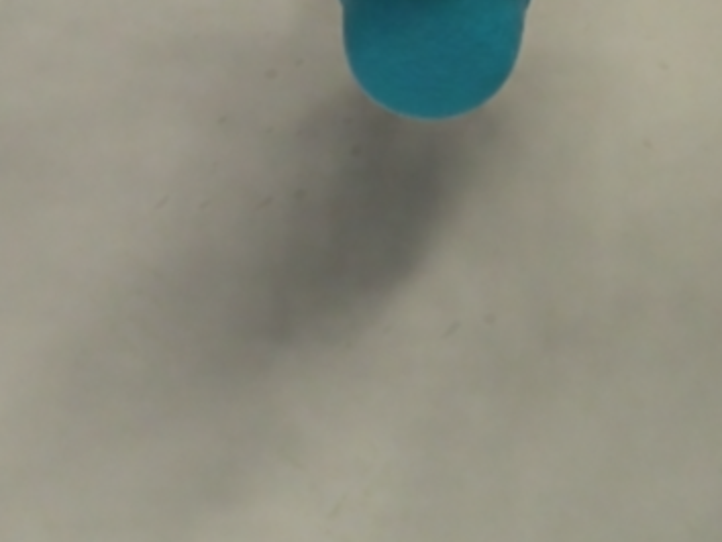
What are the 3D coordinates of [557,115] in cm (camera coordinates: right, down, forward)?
(6.6, -5.2, 34.4)

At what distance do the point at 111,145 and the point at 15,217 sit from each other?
4.0 cm

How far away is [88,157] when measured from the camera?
1.080 ft

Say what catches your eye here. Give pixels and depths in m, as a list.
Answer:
- blue cylinder (419, 1): 0.229 m

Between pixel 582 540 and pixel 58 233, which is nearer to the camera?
pixel 582 540

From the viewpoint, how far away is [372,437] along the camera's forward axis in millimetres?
278

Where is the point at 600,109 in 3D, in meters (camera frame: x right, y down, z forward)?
(0.080, -0.055, 0.346)

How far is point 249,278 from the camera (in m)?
0.305

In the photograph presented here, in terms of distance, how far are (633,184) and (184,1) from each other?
0.174 meters

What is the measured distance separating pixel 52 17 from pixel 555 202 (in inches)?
7.66

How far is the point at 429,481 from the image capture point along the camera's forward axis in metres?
0.272

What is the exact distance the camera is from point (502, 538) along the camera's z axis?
0.264 metres

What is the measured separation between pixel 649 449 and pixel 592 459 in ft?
0.051

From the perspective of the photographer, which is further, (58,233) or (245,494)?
(58,233)

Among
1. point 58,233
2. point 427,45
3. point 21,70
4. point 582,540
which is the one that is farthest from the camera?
point 21,70

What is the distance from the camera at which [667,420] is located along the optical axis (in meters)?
0.283

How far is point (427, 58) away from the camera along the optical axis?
0.235 meters

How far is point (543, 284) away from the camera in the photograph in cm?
30.6
